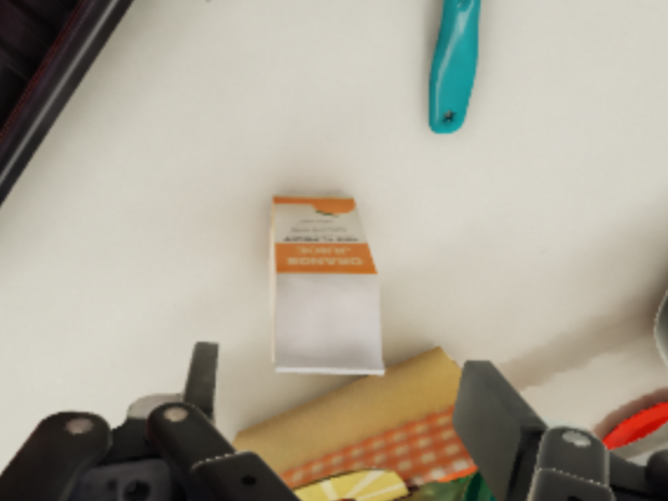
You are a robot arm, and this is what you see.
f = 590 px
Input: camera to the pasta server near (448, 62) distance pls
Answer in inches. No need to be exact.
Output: Depth: 10 inches.
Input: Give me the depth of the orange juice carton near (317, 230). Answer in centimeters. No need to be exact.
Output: I'd estimate 25 centimeters.
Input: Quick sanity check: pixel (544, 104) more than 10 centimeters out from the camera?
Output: yes
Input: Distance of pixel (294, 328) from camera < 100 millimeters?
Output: no
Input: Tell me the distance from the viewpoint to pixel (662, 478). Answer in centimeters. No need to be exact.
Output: Estimated at 12 centimeters.
